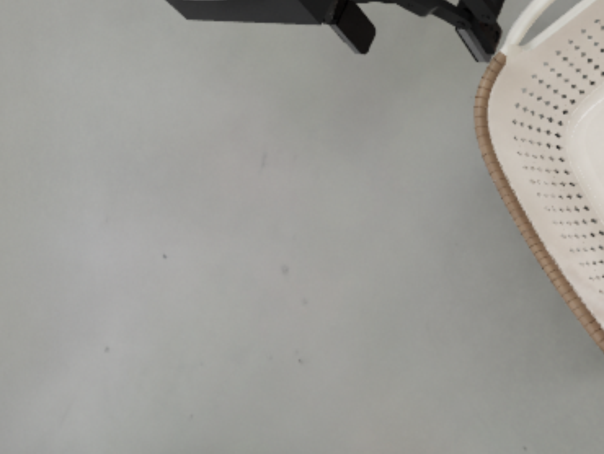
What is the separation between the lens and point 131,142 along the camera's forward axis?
1013 millimetres

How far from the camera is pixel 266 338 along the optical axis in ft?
2.811

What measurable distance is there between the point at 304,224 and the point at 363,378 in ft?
0.588

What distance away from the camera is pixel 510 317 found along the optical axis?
68.5 centimetres

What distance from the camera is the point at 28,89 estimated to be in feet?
3.815

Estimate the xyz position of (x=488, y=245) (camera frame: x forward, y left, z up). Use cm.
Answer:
(70.0, -18.0, -1.7)

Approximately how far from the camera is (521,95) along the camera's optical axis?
1.903 ft

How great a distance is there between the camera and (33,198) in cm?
113.8

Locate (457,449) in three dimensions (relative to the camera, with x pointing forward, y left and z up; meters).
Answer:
(0.712, -0.150, -0.211)

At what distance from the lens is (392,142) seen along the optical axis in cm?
76.8

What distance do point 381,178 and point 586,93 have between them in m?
0.229

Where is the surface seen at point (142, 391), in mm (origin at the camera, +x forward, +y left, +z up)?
(974, 202, -208)

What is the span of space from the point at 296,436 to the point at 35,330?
19.21 inches

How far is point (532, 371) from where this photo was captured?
67.0cm

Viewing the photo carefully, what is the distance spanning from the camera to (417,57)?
75.4cm

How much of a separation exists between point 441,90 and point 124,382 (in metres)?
0.568
